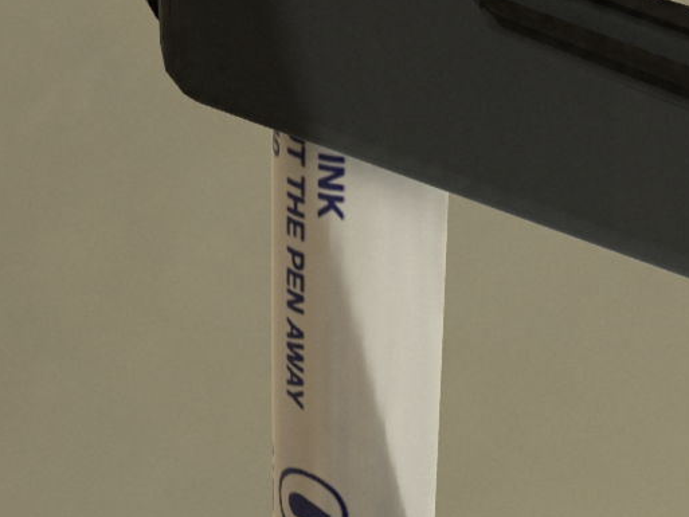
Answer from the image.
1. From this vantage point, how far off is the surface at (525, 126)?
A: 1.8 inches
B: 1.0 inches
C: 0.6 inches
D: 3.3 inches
D
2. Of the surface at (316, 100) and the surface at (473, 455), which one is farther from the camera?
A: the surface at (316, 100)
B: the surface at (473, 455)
B
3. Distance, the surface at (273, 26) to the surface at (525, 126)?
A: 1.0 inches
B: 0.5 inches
B
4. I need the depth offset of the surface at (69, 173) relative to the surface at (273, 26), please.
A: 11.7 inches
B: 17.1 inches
B
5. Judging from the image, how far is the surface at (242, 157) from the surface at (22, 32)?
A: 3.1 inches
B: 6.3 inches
A
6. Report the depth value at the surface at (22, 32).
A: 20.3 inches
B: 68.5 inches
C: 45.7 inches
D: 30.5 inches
A
